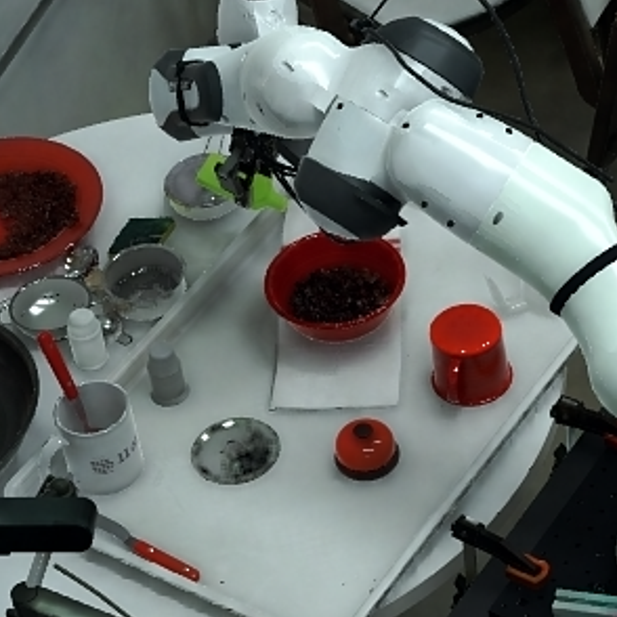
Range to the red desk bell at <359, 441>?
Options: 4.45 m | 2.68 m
2.68 m
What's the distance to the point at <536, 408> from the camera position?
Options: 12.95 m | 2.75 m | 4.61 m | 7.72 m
2.75 m
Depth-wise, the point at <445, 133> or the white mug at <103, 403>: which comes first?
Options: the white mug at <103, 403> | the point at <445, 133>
the point at <445, 133>
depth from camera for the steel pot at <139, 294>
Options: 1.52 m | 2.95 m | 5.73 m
2.95 m
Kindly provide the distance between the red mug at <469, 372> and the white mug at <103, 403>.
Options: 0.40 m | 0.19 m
0.40 m
